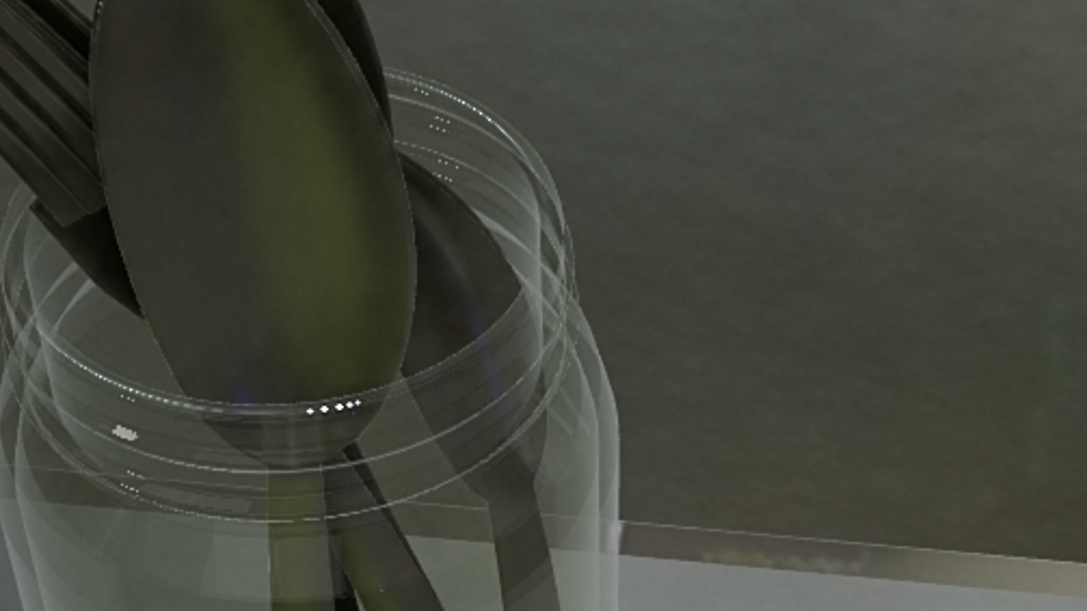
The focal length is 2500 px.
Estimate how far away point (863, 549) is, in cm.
46.3
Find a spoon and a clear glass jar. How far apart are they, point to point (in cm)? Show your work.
Spoon: pixel (303, 255), depth ≈ 31.7 cm
Clear glass jar: pixel (240, 590), depth ≈ 30.3 cm
Gap across the image ≈ 4.2 cm
Depth gap = 31.7 - 30.3 = 1.4 cm
Distance = √(gap across the image² + depth gap²) = √(4.2² + 1.4²) = 4.4 cm
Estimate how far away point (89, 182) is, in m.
0.308
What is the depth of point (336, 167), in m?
0.307
